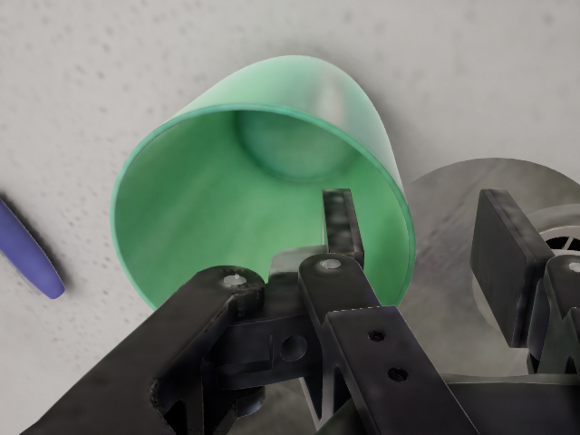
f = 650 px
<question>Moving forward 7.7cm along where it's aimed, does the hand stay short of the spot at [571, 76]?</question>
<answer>no</answer>
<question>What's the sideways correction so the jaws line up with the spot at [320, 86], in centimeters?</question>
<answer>2.4cm to the left</answer>
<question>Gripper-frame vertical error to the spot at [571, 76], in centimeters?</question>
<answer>2.6cm up</answer>
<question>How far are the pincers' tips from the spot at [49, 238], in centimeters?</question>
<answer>17.3cm</answer>
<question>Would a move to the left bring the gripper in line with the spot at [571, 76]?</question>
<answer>no</answer>
